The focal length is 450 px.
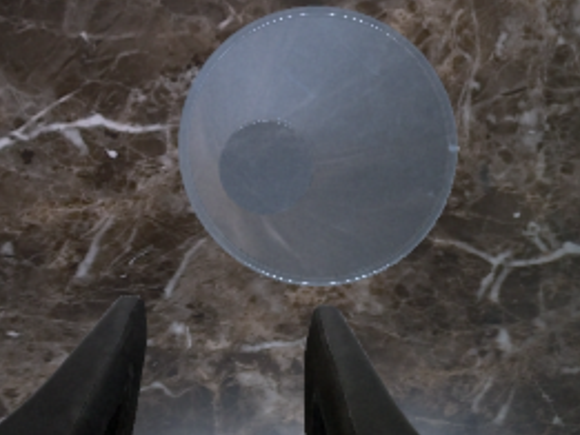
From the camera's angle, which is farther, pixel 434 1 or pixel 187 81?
pixel 434 1

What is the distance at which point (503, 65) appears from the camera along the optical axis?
0.294m

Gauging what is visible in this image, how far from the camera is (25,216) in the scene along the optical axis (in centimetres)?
25.0

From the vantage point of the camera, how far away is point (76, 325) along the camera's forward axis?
260 millimetres

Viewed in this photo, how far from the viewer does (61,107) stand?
0.249 m

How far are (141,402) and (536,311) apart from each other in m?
0.247

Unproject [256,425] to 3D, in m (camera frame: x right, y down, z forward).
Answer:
(-0.023, 0.123, 0.282)

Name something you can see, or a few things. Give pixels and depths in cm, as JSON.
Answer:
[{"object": "tall blue-grey glass", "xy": [303, 178], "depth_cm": 27.4}]

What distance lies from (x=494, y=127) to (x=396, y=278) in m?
0.111

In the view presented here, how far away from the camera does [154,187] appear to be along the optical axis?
0.860 ft

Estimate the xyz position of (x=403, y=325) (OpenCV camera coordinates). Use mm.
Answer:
(66, 64, 294)

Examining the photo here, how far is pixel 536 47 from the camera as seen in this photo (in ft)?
0.976

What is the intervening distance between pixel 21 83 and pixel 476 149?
27.9cm

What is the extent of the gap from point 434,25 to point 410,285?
16.0 centimetres

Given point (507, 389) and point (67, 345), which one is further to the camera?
point (507, 389)

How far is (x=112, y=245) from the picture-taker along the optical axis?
0.260 metres

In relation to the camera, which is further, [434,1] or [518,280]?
[518,280]

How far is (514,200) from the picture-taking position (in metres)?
0.301
